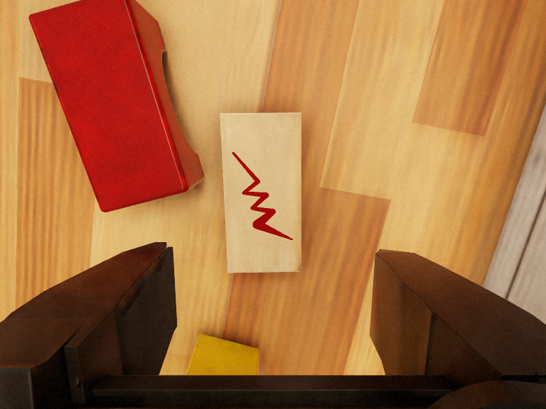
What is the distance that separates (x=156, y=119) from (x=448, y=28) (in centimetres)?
11.1

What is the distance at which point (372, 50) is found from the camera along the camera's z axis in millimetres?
128

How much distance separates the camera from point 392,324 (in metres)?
0.073

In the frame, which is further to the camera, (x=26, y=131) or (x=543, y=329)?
(x=26, y=131)

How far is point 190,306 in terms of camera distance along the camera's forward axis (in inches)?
5.96

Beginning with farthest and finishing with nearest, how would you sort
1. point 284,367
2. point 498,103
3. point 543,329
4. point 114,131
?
point 284,367 > point 498,103 > point 114,131 > point 543,329

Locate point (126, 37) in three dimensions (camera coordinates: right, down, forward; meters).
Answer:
(-0.042, -0.048, 0.098)

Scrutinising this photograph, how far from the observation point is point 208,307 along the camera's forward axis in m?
0.151

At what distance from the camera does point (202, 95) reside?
0.131 meters

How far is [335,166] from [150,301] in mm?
92

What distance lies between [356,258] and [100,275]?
106 millimetres

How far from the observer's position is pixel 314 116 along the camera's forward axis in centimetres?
13.3

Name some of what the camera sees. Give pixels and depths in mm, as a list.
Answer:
- red arch block (135, 143): 105 mm
- wooden block (271, 232): 127 mm

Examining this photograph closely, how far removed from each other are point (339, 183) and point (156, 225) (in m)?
0.078

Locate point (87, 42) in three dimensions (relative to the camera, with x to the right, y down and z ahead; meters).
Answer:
(-0.054, -0.047, 0.099)

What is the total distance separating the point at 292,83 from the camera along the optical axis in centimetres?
13.1

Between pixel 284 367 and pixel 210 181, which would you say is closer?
pixel 210 181

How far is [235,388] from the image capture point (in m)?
0.050
